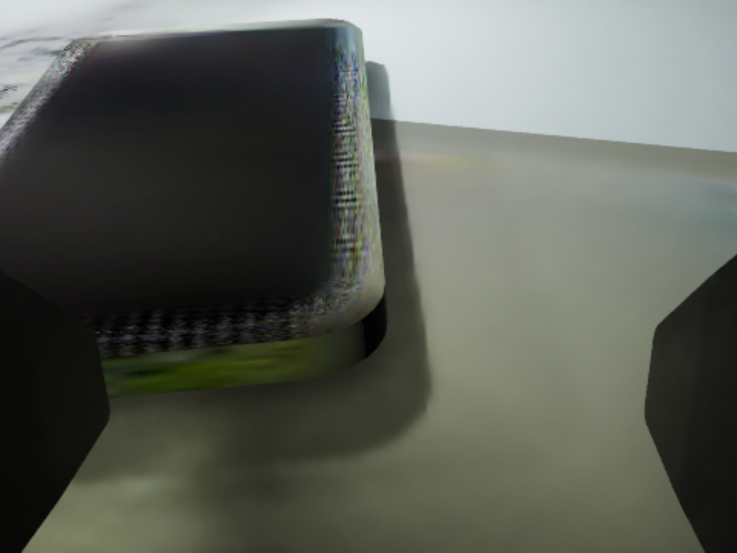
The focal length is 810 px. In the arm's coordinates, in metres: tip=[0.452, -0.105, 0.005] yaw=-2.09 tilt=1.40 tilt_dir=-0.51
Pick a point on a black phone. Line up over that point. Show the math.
Black phone: pixel (105, 206)
Going straight down, the gripper lands at: (390, 542)
Error right in the picture ≈ -0.058 m
Error up in the picture ≈ 0.071 m
Picture right, in the arm's axes = (cos(yaw), sin(yaw)) = (cos(-2.09), sin(-2.09)) = (-0.496, -0.868)
Picture up, in the arm's axes = (-sin(yaw), cos(yaw)) = (0.868, -0.496)
Move = error right × picture right + error up × picture up = -0.058 × (-0.496, -0.868) + 0.071 × (0.868, -0.496) = (0.090, 0.015) m
New position = tip + move = (0.452, -0.105) + (0.090, 0.015) = (0.542, -0.090) m
Length of the move = √(0.090² + 0.015²) = 0.091 m
Lined up to begin with (within 0.02 m)? 0.091 ≥ 0.02, so no
